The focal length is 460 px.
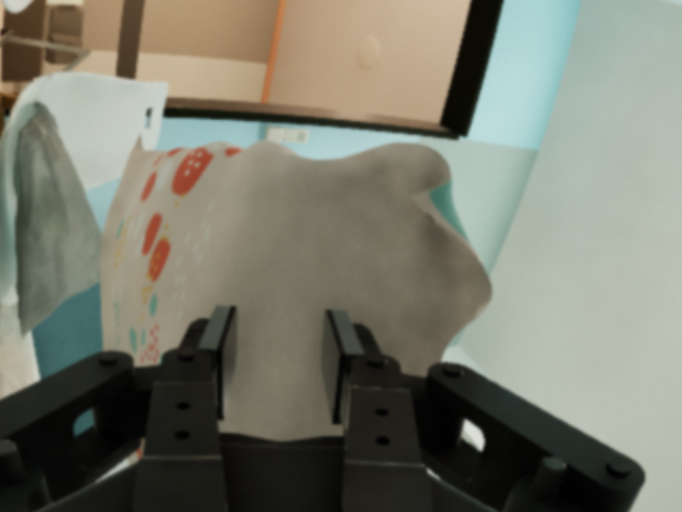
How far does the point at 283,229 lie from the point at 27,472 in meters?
0.138

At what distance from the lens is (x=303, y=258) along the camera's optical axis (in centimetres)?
18.5

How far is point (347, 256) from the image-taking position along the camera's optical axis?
0.180 metres

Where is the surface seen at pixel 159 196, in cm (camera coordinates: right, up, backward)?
(-14.3, 4.7, -34.3)

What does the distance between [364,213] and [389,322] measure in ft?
0.140

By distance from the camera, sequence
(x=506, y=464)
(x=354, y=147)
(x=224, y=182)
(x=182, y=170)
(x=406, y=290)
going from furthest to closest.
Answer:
(x=354, y=147) → (x=182, y=170) → (x=224, y=182) → (x=406, y=290) → (x=506, y=464)

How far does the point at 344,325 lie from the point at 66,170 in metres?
0.858

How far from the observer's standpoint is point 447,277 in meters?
0.161

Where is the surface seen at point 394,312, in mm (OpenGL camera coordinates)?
(21, -21, -175)

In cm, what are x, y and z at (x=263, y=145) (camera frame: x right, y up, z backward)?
(-4.0, 5.7, -23.2)

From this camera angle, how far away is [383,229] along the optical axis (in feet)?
0.565

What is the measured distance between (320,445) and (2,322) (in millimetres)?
1278

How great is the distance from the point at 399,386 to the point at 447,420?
0.016 meters

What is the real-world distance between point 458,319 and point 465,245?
46mm

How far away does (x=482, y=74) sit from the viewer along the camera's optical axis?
180.9 centimetres

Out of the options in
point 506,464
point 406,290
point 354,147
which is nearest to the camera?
point 506,464

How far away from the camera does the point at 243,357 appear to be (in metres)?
0.187

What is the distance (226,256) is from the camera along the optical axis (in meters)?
0.208

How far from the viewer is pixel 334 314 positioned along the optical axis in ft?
0.479

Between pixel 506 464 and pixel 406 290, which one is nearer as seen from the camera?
pixel 506 464

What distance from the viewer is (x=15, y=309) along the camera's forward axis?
1052 mm

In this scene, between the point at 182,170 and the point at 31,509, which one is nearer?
the point at 31,509

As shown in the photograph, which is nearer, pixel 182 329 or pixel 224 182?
pixel 182 329
